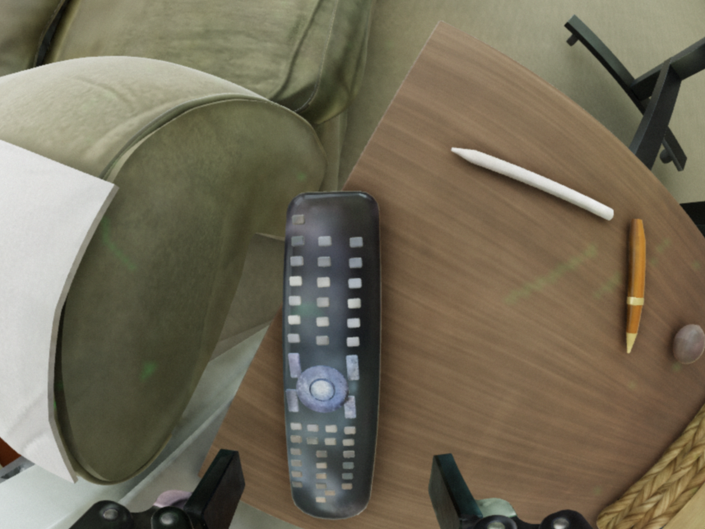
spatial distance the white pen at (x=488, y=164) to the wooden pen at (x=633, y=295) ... 15.2 centimeters
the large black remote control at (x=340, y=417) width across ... 5.1 centimeters
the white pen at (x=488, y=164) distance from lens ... 17.0 centimeters
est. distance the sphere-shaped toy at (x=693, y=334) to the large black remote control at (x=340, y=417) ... 29.5 centimeters
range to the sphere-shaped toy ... 14.2 centimeters
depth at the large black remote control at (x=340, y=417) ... 15.4 centimeters
